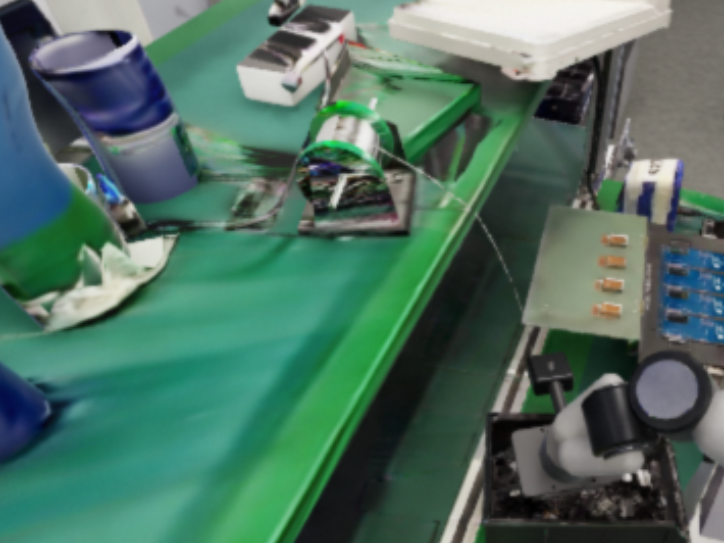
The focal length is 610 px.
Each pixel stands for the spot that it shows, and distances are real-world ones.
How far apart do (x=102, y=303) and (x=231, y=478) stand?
0.179 meters

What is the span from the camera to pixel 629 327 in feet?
2.236

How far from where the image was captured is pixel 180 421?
0.410 m

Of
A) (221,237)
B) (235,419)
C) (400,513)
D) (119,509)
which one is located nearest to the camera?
(119,509)

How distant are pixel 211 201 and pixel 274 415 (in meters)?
0.243

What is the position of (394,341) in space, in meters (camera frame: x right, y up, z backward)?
(0.026, -0.051, -0.433)

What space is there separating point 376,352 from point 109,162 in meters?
0.281

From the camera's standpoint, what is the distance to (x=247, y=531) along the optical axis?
0.345 m

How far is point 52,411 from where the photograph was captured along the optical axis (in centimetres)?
43.3

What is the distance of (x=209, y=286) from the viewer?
500 millimetres

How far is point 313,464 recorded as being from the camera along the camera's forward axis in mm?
369

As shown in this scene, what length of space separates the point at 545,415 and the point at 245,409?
0.350m

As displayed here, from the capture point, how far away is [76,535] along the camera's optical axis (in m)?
0.364

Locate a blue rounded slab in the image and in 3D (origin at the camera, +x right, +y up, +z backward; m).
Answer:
(39, 227), at (-0.189, 0.022, -0.456)

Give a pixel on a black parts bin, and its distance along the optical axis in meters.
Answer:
[641,535], 0.534 meters

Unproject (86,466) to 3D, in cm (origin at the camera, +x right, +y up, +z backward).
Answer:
(-15.1, -11.6, -39.7)

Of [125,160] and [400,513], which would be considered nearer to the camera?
[125,160]

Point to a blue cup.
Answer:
(145, 166)

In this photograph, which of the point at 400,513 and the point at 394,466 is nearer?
the point at 400,513

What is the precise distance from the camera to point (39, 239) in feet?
1.499
